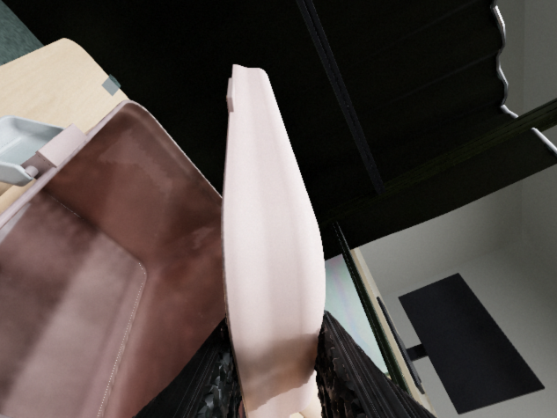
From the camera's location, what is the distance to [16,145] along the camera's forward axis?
0.498 feet

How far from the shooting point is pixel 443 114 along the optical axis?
5.065 ft

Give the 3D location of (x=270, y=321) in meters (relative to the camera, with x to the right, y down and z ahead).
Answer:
(-0.002, 0.026, 0.070)

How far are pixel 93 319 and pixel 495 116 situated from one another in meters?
1.898

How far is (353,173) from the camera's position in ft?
5.953

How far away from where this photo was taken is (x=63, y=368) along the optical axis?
0.213 meters

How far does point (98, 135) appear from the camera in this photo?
0.241 meters

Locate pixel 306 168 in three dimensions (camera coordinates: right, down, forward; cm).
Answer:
(16.5, -23.7, 176.7)

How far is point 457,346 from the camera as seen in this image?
151.0cm

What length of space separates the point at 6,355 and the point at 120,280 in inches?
4.33

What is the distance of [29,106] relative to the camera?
30.0 centimetres

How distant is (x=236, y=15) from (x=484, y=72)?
1.194m

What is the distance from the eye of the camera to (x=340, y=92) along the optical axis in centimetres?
119.8

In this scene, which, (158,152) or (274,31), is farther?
(274,31)

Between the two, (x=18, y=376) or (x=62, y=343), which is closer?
(x=18, y=376)

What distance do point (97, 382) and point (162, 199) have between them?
15.6 centimetres

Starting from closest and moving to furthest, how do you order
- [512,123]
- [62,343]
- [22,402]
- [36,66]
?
1. [22,402]
2. [62,343]
3. [36,66]
4. [512,123]

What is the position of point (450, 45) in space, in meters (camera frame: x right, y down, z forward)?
(0.766, -0.731, 1.347)

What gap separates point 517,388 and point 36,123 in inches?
72.05

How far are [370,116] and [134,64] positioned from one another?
1158mm

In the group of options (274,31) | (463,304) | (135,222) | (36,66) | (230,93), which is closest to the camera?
(230,93)

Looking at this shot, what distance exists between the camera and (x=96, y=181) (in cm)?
27.0

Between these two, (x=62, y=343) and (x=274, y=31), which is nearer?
(x=62, y=343)
